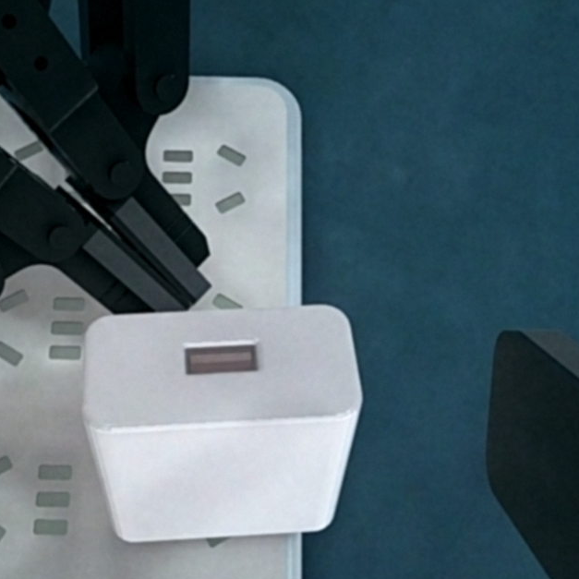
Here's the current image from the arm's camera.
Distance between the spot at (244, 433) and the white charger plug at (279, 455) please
1.2 centimetres
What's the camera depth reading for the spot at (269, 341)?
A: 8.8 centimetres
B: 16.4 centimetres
B: 16.4 centimetres
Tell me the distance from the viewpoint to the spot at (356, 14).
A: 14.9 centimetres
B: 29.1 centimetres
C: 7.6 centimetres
B: 29.1 centimetres
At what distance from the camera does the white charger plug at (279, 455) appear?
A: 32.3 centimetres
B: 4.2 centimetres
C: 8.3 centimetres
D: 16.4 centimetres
D: 16.4 centimetres
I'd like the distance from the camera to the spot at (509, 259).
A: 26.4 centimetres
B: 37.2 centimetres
A: 26.4 centimetres
